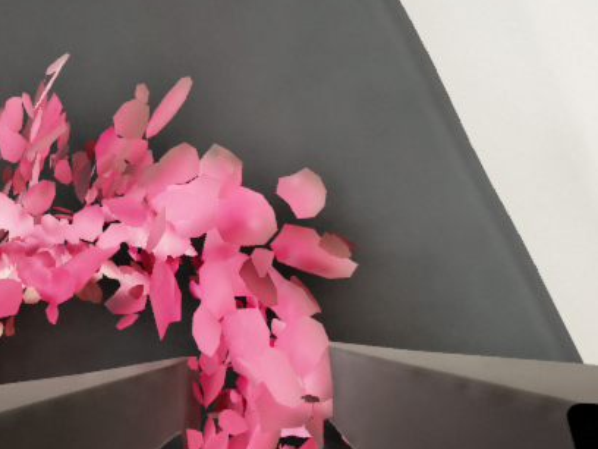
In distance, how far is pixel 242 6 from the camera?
11.0cm

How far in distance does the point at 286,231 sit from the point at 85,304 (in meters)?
0.056

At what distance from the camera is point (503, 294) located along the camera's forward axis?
0.105 meters

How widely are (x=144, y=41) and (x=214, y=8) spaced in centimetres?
1.8

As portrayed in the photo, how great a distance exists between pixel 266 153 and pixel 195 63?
2.7 cm

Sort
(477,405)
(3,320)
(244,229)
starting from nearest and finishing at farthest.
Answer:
(477,405), (244,229), (3,320)

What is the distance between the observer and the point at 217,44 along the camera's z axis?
108 mm

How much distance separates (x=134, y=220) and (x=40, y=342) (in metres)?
0.055

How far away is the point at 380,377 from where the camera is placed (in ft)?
0.117

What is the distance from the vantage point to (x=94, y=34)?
10.7cm

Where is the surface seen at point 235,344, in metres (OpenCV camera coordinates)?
(-0.009, 0.017, 0.065)

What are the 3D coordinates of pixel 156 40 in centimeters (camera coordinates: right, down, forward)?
(-3.3, -4.3, 10.8)

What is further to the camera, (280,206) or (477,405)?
(280,206)

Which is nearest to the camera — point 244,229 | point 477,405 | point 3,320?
point 477,405

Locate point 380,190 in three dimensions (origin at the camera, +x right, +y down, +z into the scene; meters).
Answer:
(0.018, -0.008, 0.106)

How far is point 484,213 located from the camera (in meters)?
0.107

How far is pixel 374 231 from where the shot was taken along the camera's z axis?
105 mm

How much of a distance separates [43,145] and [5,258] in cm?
1.6

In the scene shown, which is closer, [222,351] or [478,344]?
[222,351]

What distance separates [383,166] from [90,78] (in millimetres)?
70

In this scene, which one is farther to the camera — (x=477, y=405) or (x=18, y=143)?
(x=18, y=143)

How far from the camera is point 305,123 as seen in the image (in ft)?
0.351

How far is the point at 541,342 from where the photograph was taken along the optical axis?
0.341 ft
